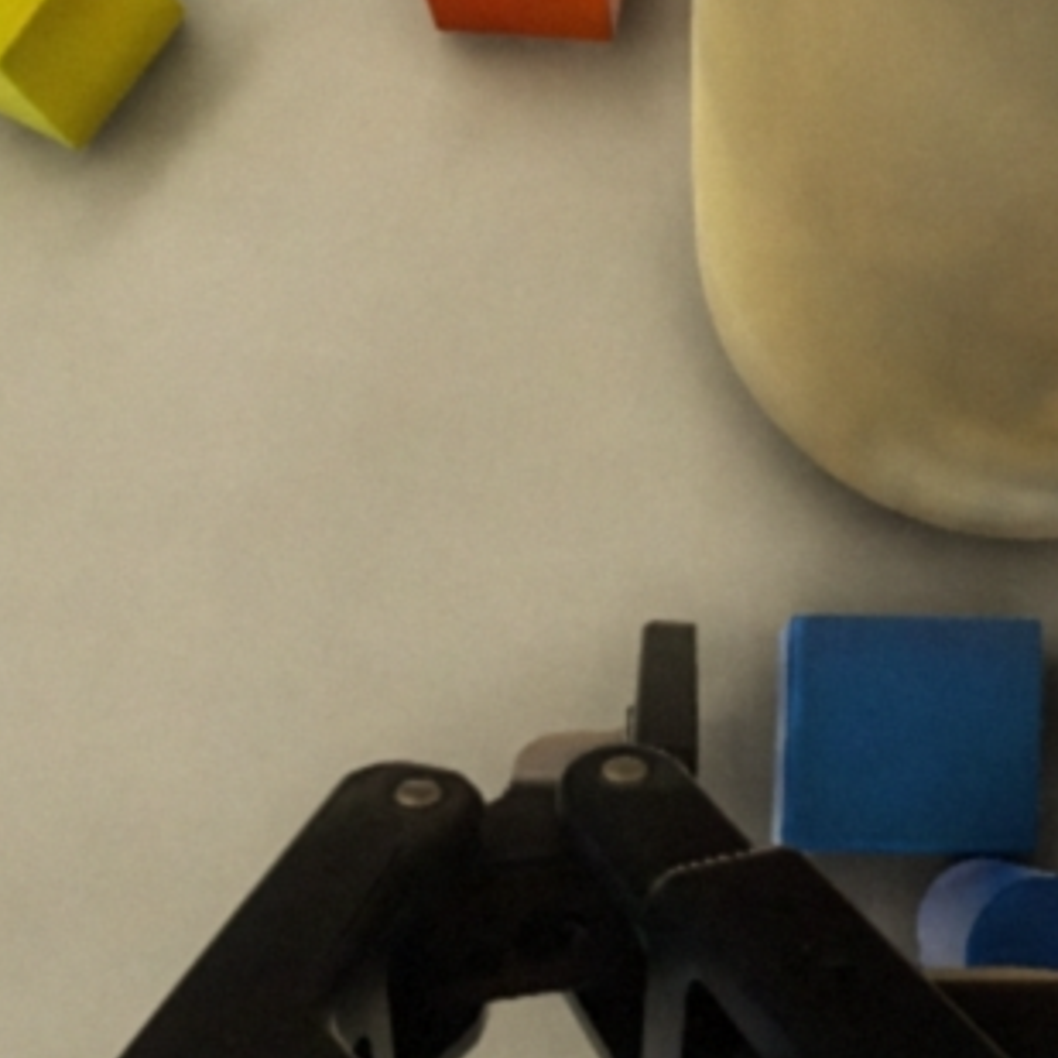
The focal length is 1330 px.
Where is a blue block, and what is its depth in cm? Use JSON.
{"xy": [963, 765], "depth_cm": 16.1}
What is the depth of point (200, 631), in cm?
18.6
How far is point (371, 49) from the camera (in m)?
0.20
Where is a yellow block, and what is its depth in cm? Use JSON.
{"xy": [29, 15], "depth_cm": 17.2}
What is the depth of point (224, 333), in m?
0.19
